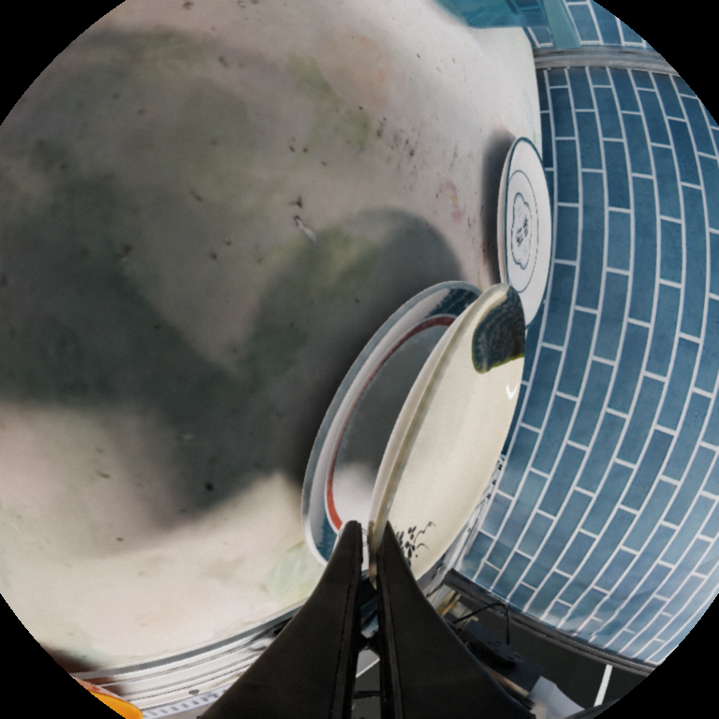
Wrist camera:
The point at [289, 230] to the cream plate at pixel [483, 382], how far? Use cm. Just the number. 13
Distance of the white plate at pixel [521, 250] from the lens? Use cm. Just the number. 23
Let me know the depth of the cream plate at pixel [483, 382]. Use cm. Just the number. 16
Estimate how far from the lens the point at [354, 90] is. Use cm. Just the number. 9
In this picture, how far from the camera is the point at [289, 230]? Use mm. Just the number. 89
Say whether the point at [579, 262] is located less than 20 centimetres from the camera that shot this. nope
